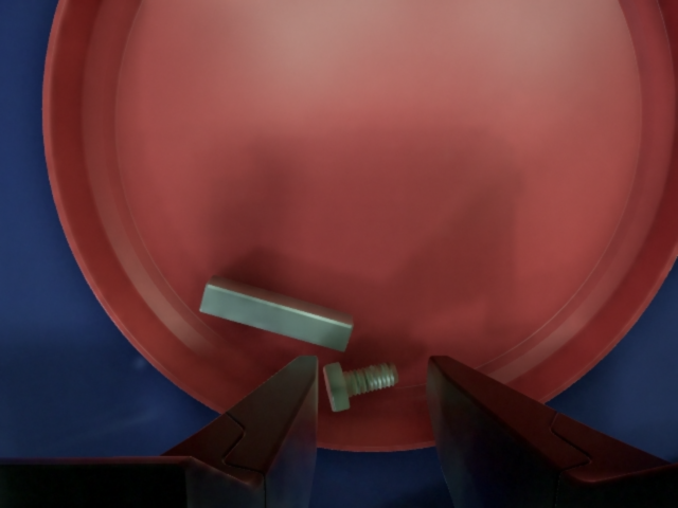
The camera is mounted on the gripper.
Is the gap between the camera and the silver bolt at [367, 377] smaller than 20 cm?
Yes
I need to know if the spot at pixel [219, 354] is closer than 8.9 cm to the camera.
No
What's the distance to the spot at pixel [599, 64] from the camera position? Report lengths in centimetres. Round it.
10
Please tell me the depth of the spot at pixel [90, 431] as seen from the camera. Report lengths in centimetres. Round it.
12
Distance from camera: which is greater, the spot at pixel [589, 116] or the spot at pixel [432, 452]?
spot at pixel [432, 452]
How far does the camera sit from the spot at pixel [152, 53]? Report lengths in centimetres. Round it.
10
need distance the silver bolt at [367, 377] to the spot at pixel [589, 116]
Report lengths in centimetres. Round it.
7
